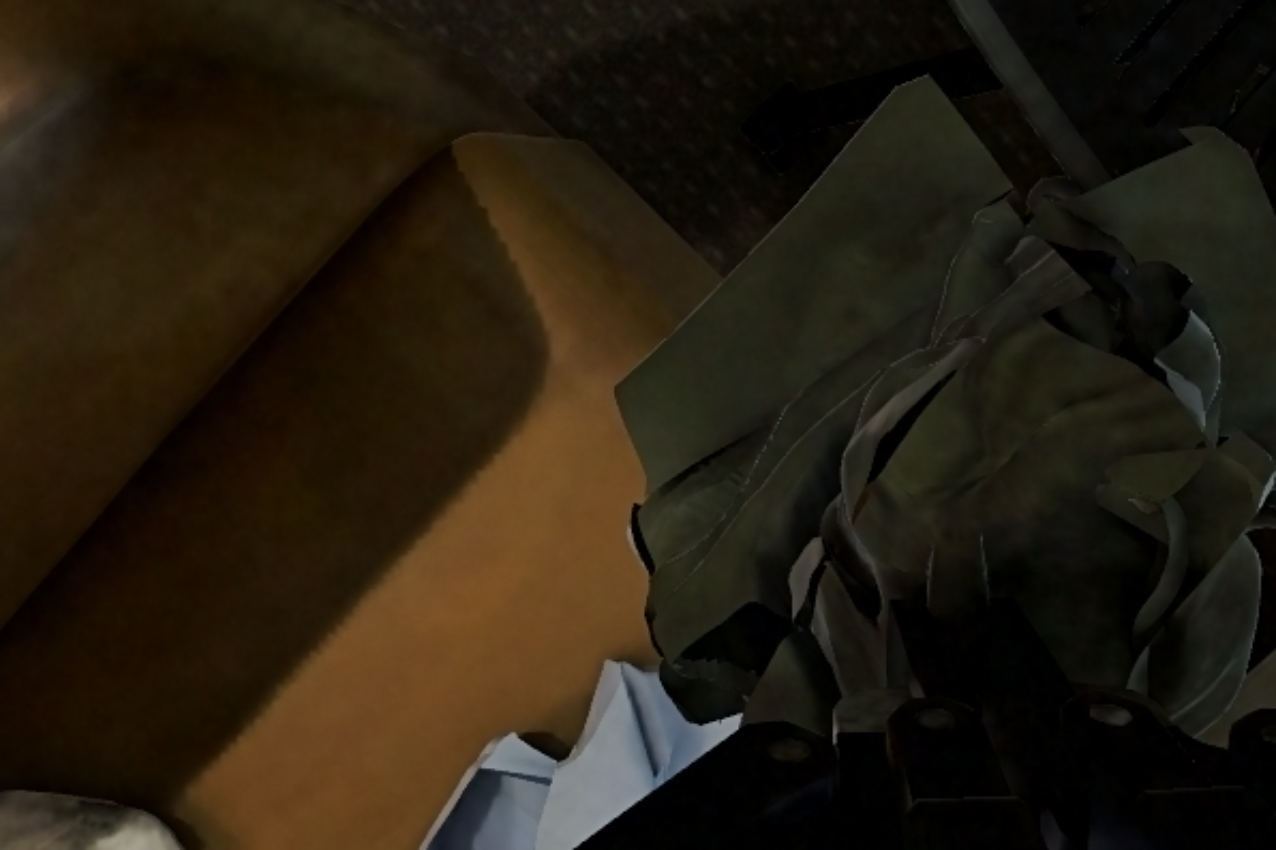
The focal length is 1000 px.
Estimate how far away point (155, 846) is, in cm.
49.7
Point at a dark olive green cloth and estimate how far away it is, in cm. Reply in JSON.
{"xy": [1075, 399], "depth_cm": 16.4}
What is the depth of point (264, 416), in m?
0.475
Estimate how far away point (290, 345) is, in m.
0.468
